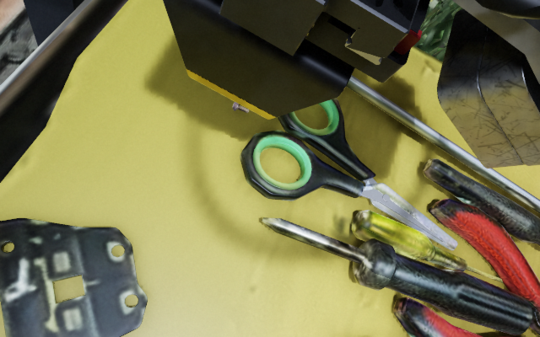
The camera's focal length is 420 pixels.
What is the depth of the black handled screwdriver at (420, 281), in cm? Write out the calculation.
Actual size ~ 13.8 cm
Endpoints: (263, 222), (530, 322)
Apparent size = sqrt((530 - 263)**2 + (322 - 222)**2) = 285 px
Distance from the camera = focal length * actual size / apparent size = 420 * 13.8 / 285 = 20.3 cm
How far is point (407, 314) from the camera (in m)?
0.192
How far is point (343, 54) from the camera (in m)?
0.102
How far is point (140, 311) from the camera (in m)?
0.166
